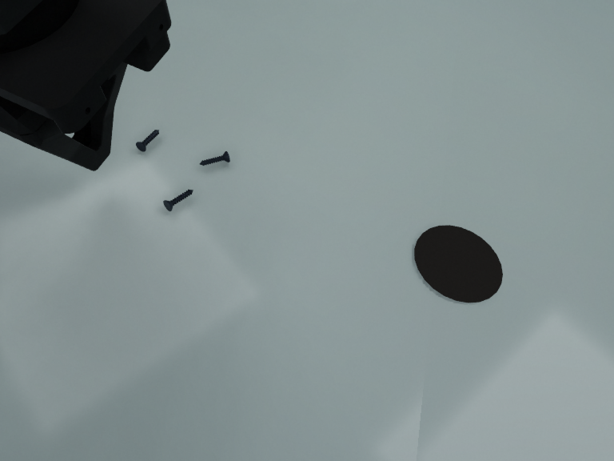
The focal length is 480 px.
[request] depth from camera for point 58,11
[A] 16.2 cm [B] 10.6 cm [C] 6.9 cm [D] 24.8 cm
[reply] [A]
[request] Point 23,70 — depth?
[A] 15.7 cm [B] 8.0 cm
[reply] [A]
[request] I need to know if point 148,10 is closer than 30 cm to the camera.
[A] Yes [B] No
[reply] [A]
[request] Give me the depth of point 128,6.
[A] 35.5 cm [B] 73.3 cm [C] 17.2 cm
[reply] [C]
